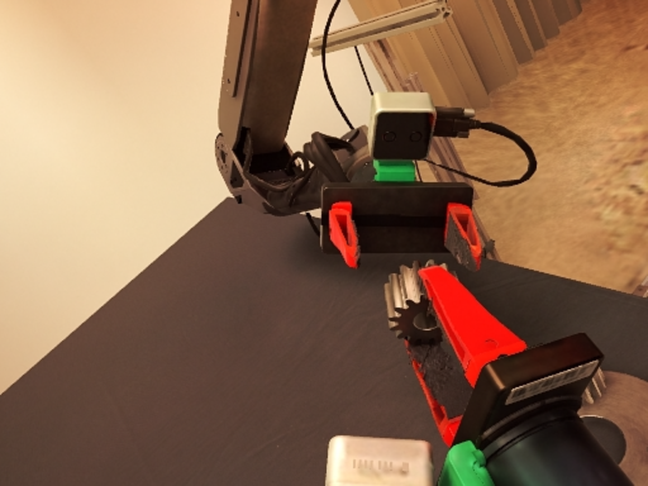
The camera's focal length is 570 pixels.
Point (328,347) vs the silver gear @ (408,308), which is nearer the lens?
silver gear @ (408,308)

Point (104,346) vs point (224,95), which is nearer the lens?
point (224,95)

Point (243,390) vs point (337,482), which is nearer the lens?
point (337,482)

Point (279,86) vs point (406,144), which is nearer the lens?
point (406,144)

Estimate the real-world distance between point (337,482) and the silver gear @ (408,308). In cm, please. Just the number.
10.8

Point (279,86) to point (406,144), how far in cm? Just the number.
34.5

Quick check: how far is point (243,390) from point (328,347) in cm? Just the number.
12.6

